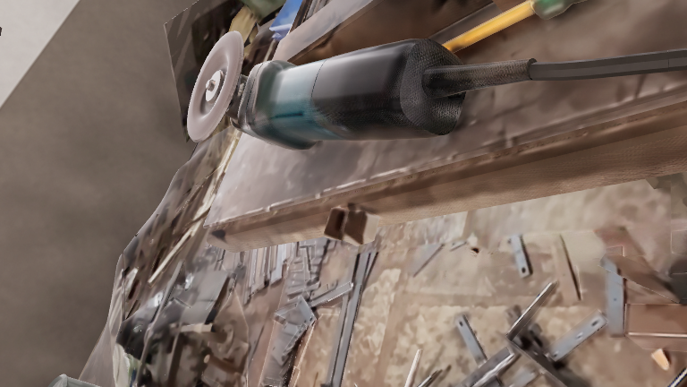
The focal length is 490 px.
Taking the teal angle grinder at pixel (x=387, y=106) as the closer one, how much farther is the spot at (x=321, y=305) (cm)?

129.1

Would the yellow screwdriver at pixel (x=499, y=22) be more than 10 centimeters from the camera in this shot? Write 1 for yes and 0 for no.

1

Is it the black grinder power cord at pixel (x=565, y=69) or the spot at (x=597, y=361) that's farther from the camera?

spot at (x=597, y=361)

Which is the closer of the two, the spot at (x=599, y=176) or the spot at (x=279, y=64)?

spot at (x=599, y=176)

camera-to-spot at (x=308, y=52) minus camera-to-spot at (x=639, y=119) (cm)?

20.0

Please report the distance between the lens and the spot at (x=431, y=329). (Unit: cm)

119.3

